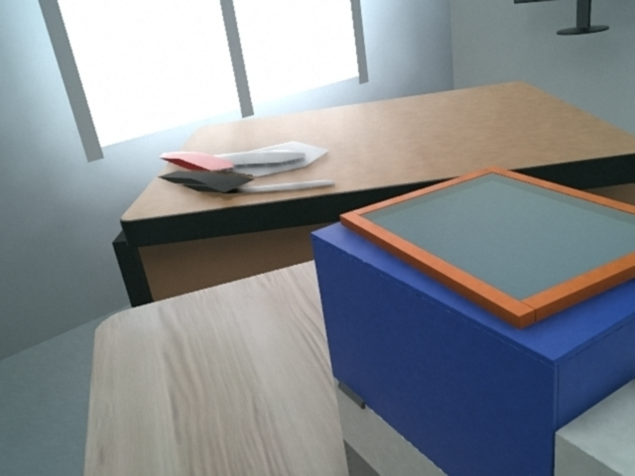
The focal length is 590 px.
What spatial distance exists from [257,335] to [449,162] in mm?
589

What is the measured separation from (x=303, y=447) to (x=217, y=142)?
44.22 inches

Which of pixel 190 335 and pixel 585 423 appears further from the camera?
pixel 190 335

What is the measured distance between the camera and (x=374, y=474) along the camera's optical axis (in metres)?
0.364

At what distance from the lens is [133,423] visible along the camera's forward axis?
1.690ft

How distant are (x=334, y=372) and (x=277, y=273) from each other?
1.276ft

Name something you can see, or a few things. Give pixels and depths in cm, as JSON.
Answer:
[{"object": "orange-framed panel", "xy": [543, 261], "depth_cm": 25.1}]

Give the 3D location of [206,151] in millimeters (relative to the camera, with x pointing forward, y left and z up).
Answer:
(1408, 265, 208)

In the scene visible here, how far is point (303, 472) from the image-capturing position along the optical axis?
0.436 m

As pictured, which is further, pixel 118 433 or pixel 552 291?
pixel 118 433

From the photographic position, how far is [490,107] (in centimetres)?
140.4

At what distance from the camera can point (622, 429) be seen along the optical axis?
0.206 meters

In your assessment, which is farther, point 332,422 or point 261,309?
point 261,309

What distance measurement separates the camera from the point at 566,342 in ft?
0.679

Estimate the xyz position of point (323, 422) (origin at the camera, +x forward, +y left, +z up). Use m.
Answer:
(0.482, -0.005, -0.152)

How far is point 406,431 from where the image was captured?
309 millimetres

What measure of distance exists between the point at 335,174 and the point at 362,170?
1.98 inches

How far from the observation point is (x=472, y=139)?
1.178 m
